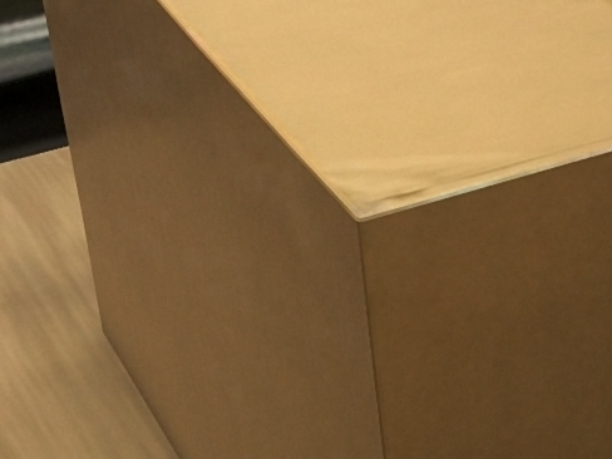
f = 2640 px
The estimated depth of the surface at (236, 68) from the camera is 922 mm.
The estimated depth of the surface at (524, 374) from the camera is 843 mm.
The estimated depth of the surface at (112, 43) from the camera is 1103 mm.
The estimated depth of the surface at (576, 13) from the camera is 928 mm.
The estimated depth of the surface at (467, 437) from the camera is 845 mm.
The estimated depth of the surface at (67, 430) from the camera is 1230 mm.
